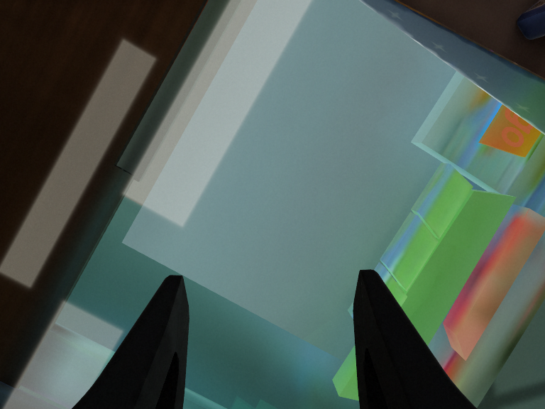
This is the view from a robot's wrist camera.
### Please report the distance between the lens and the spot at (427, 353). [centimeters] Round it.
Depth: 8 centimeters.

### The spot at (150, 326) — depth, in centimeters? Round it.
Approximately 9 centimeters.

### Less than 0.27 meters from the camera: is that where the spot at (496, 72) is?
yes

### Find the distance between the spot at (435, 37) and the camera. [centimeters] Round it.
Estimated at 21 centimeters.

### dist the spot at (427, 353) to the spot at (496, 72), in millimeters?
I get 151 millimeters.

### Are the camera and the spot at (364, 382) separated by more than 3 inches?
yes

